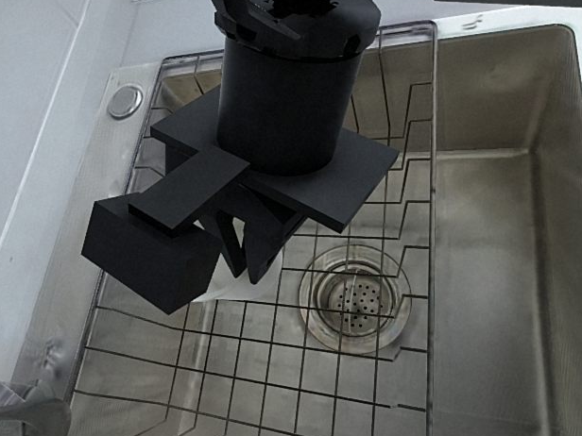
Question: Roughly how far is point (x=209, y=72) from the wire sink rack at (x=431, y=331) in the actual scene, in inches?
Answer: 11.6

Question: What's the z-distance of the wire sink rack at (x=431, y=331) from the camera, in inches?
Answer: 11.9

Question: Where along the depth axis is point (x=134, y=72), counting from the camera, in inches?
Answer: 18.6

Question: i need the depth for point (x=129, y=67)
I need it in inches.
Answer: 18.8

Question: What is the true 3D distance from point (x=129, y=67) to point (x=465, y=220), in inches?
Answer: 14.6

